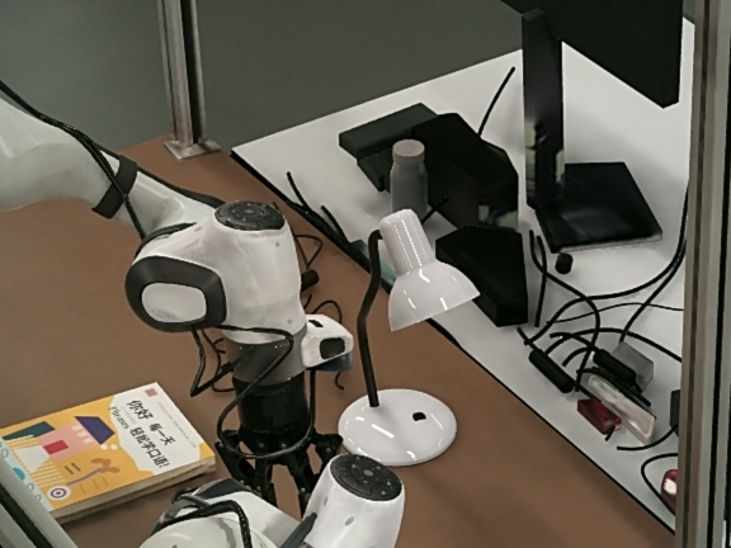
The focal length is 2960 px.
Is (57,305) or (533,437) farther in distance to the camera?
(57,305)

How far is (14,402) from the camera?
369.4 cm

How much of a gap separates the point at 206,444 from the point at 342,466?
3.014 feet

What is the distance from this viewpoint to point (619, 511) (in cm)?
348.8

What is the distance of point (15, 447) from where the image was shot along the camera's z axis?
3.576 metres

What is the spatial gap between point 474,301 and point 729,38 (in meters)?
0.949

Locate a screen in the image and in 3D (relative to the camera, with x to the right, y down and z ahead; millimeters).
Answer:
[654, 42], at (357, -286, 3650)

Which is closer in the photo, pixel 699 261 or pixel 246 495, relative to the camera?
pixel 246 495

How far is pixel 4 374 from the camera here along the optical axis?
3.743 m

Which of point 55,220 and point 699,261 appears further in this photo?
point 55,220

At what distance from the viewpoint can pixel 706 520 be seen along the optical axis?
10.918ft

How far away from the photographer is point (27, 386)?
3.721 m

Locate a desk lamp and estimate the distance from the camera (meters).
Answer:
(382, 417), 3.595 meters

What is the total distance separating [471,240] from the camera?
3.905 meters

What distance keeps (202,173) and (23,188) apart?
3.572ft

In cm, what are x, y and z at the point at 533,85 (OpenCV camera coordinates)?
(22.1, -24.7, 388.3)

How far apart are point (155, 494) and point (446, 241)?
0.595 meters

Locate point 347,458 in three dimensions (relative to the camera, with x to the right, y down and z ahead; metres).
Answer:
(-0.017, 0.167, 2.683)

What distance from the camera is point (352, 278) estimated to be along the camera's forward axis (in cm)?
389.9
